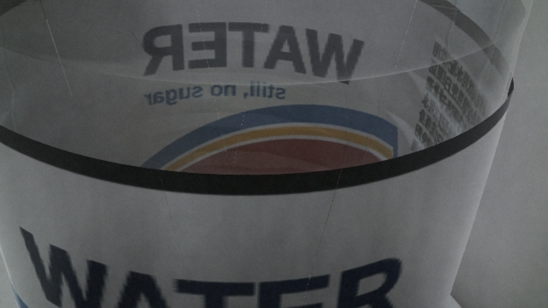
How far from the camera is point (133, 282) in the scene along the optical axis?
5.7 centimetres

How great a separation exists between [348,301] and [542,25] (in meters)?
0.197

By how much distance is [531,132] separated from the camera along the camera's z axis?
241mm

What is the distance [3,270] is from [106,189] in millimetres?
275

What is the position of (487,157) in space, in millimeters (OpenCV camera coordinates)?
(21, 0, 65)

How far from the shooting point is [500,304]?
0.902ft

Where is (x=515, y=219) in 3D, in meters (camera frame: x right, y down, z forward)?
(0.095, 0.026, 0.257)

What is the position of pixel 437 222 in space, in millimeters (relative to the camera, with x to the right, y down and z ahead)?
(15, 6, 61)

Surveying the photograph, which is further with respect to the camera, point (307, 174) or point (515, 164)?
point (515, 164)

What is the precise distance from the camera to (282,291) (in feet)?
0.186

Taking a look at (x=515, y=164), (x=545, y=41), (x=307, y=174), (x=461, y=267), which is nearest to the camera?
(x=307, y=174)

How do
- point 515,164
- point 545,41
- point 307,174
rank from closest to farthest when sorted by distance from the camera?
point 307,174 → point 545,41 → point 515,164

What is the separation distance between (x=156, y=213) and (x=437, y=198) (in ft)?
0.082

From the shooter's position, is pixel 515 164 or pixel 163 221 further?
pixel 515 164

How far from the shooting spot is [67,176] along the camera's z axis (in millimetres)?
53

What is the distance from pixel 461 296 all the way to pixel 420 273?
25.5 centimetres

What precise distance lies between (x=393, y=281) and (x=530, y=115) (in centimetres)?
19.8

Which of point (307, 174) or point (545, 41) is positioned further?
point (545, 41)

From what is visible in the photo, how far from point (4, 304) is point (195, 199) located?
26.0cm

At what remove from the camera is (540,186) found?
0.240 metres

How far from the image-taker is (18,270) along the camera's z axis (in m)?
0.066

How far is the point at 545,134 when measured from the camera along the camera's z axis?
0.234m

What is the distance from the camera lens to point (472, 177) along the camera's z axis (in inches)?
2.47
